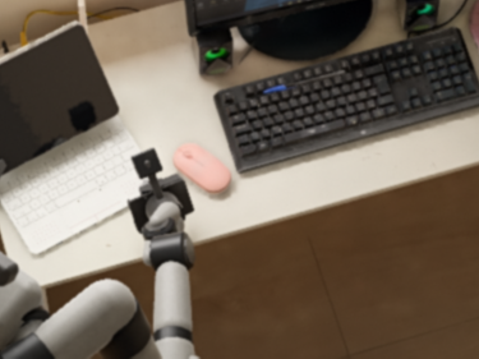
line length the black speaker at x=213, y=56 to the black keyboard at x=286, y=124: 0.18 m.
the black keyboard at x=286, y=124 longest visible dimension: 0.45 m.
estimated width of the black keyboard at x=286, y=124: 0.15 m.
